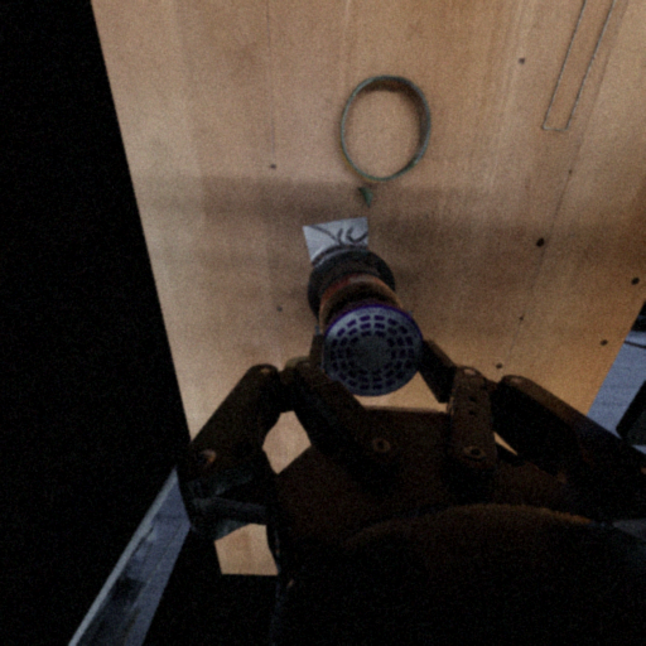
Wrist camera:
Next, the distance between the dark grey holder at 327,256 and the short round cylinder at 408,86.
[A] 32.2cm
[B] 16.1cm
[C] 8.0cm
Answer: [B] 16.1cm
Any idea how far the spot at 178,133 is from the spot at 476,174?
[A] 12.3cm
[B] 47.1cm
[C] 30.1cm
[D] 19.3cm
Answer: [C] 30.1cm
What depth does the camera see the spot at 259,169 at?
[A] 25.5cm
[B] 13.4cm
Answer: [A] 25.5cm
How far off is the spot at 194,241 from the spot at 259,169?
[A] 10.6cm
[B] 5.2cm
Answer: [A] 10.6cm
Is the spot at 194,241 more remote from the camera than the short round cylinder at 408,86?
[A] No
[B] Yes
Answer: [B] Yes
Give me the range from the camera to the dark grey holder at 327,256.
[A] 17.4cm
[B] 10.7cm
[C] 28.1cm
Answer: [C] 28.1cm
